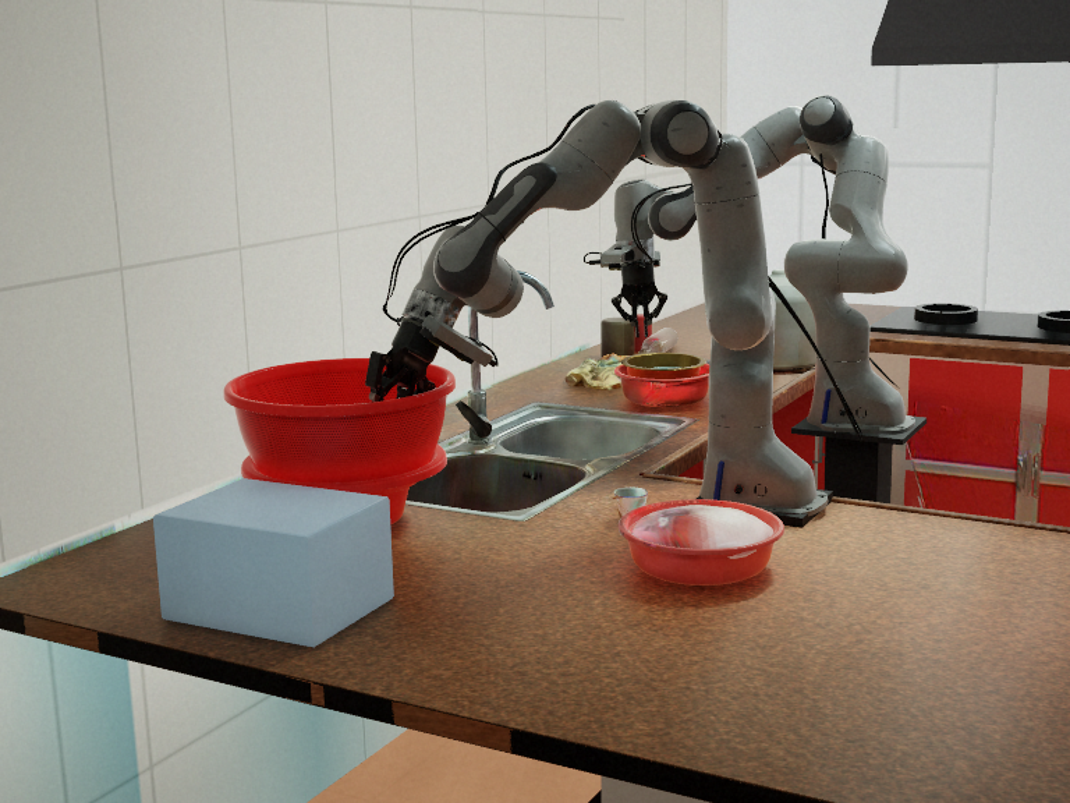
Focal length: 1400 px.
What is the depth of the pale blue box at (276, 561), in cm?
197.6
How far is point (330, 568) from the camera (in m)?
1.899
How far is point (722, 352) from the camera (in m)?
2.426
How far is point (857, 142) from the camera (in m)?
2.957
